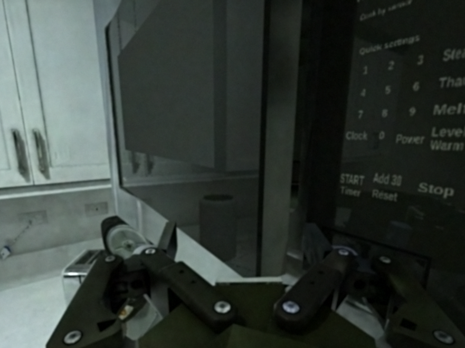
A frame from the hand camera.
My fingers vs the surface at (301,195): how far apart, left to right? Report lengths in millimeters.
right by 64 millimeters
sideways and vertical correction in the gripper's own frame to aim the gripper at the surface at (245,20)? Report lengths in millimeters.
right by 3 millimeters / up by 135 millimeters
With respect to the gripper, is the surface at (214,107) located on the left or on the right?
left
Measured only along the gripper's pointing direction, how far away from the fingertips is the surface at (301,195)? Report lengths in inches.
2.6 inches
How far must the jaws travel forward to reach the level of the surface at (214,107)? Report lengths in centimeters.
5.6 centimeters
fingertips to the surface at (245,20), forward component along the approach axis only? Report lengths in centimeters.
2.6 centimeters
